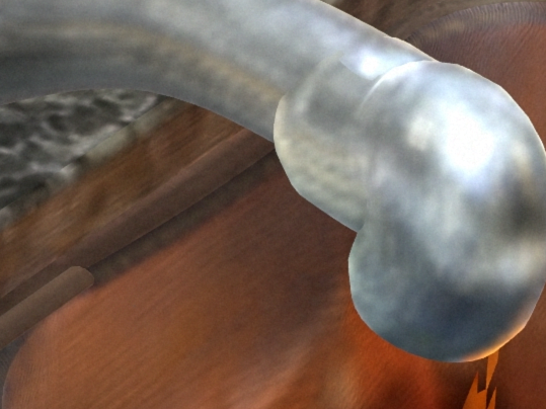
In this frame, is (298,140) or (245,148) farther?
(245,148)

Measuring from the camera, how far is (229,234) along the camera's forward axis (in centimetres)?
78.8

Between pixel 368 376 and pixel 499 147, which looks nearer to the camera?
pixel 499 147

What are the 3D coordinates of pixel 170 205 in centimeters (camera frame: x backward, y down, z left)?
(-77.2, 0.0, 2.1)

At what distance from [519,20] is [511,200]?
38.1cm

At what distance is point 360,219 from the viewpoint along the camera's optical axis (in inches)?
19.48

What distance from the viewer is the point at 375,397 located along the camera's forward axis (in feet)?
2.989

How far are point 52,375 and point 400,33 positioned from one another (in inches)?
5.42

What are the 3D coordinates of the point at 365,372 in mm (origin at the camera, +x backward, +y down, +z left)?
(-903, 40, -22)

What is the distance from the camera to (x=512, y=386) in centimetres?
91.9

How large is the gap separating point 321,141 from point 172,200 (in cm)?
27.9

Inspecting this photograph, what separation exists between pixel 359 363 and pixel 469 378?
0.110ft

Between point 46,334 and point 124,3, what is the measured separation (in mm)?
216

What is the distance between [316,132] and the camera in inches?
19.53

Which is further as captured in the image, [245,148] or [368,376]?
[368,376]

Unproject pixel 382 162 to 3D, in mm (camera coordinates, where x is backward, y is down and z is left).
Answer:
(-487, -5, -14)

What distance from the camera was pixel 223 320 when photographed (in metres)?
0.807

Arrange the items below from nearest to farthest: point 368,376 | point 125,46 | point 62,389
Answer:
point 125,46, point 62,389, point 368,376

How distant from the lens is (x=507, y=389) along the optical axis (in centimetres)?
92.0

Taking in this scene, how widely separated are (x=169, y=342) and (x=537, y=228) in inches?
12.08

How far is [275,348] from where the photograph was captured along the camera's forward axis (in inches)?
33.22

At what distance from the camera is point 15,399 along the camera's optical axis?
737 millimetres

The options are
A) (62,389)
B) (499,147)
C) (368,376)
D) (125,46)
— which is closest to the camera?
(499,147)
